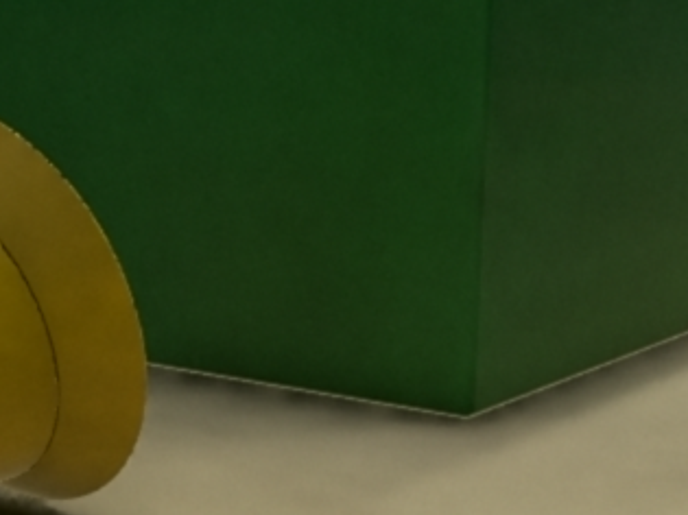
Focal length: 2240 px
Operator: what depth is the surface at [481, 125] at
Answer in a sentence.
Robot: In camera coordinates, the surface at [481, 125] has a depth of 24.6 cm.
Operator: Compared to the surface at [51, 297], how much farther from the lens is the surface at [5, 49]? Answer in a sentence.
Robot: In this image, the surface at [5, 49] is behind the surface at [51, 297] by roughly 8.5 cm.
Operator: Find the distance between the surface at [306, 169] and the camera. Answer in a sentence.
Robot: The range from the camera to the surface at [306, 169] is 25.8 cm.
Operator: What distance is the surface at [560, 404] from the camera at? Answer in a sentence.
Robot: The surface at [560, 404] lies at roughly 26.3 cm from the camera.
Operator: How far off is the surface at [512, 411] from whoever took this picture? Answer in a sentence.
Robot: The surface at [512, 411] lies at roughly 25.8 cm from the camera.
Operator: how far away is the surface at [60, 125] from the camera in this shot
Answer in a sentence.
Robot: The camera is separated from the surface at [60, 125] by 27.6 cm.
Operator: How far do you reckon the surface at [560, 404] is from the surface at [512, 411]? Answer in a sentence.
Robot: Measured point to point, the surface at [560, 404] and the surface at [512, 411] are 0.7 cm apart.
